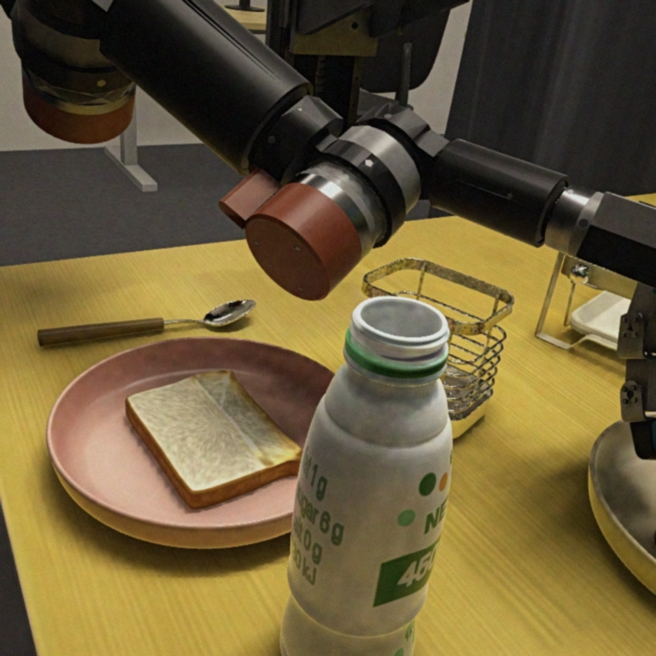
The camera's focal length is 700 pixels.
Next: the spot at (267, 653) or the dish rack at (570, 269), which is closer to the camera?
=> the spot at (267, 653)
What distance separates the spot at (178, 614) from the spoon at (66, 333)? Round it.
=> 29 cm
So how far away from us is the spoon at (66, 333) in this picture? Round it.
=> 58 cm
Less than 40 cm between the lens and the wire basket at (465, 401)?
=> no
At what distance from the camera does the spot at (513, 257) appear? Round it.
=> 87 cm
Find the real distance, not the image one, between the spot at (513, 257) and the spot at (85, 30). Round it.
=> 56 cm
